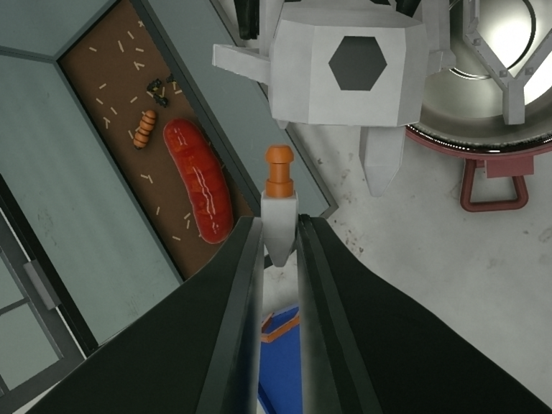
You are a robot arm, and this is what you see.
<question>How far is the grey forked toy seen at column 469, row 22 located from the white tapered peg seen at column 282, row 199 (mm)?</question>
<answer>183</answer>
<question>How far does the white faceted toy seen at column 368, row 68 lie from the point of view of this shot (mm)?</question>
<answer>80</answer>
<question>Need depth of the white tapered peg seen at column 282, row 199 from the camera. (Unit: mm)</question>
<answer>99</answer>
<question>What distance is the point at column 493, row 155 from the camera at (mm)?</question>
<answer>205</answer>
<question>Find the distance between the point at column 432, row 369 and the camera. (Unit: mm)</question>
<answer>52</answer>
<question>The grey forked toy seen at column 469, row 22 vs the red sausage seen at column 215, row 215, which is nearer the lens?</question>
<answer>grey forked toy</answer>
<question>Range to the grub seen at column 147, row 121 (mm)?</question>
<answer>316</answer>
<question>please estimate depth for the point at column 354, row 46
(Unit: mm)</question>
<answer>79</answer>
